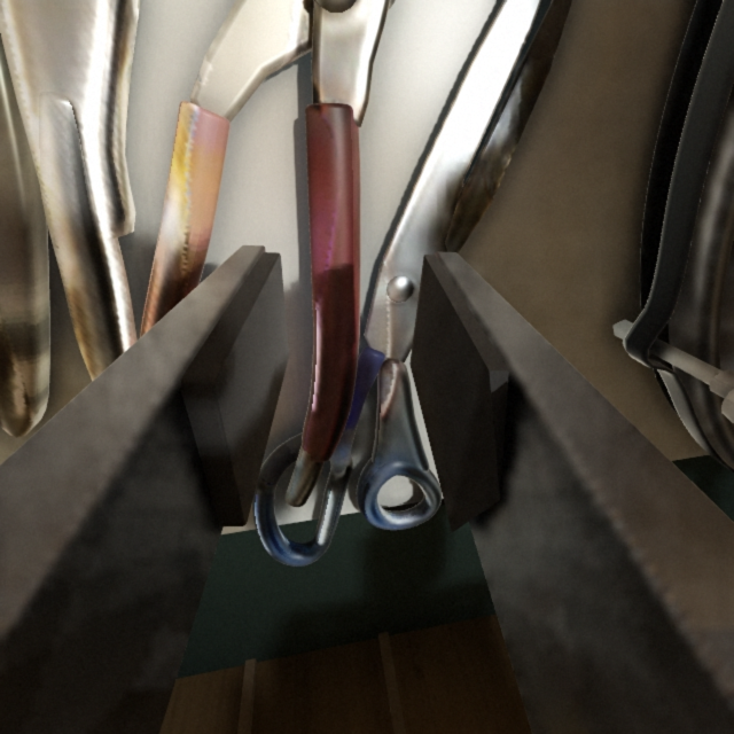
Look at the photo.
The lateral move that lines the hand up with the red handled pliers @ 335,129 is 3 millimeters to the left.
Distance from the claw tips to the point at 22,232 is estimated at 89 millimeters.
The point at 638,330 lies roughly 110 millimeters from the fingertips.
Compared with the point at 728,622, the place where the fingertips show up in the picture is higher.
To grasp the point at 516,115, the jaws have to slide right.
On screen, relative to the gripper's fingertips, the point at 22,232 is higher.
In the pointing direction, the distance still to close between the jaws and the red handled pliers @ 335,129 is 39 millimeters.
